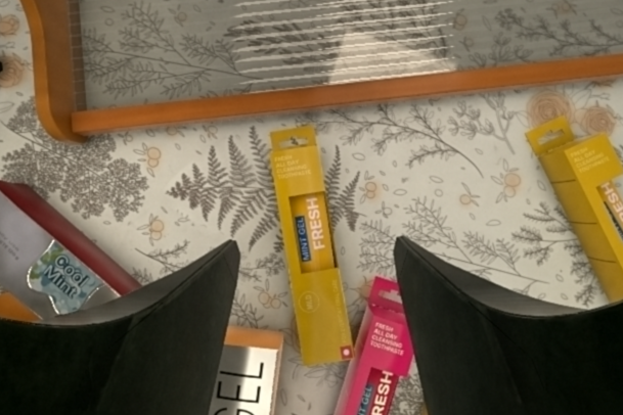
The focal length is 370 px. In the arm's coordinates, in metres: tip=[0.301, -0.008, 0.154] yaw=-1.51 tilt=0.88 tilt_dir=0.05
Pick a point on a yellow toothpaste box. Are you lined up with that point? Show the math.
Yellow toothpaste box: pixel (609, 217)
Going straight down, the gripper lands at: (314, 221)
Gap right in the image ≈ 0.214 m
Gap up in the image ≈ -0.001 m
Image right, in the arm's axes = (cos(yaw), sin(yaw)) = (cos(-1.51), sin(-1.51)) = (0.061, -0.998)
Image up, in the arm's axes = (-sin(yaw), cos(yaw)) = (0.998, 0.061)
Move = gap right * image right + gap up * image up = 0.214 * (0.061, -0.998) + (-0.001) * (0.998, 0.061) = (0.012, -0.214) m
Goal = tip + move = (0.301, -0.008) + (0.012, -0.214) = (0.313, -0.222) m
Length of the move = sqrt(0.012^2 + (-0.214)^2) = 0.214 m
Lined up (within 0.02 m)? 0.214 >= 0.02, so no
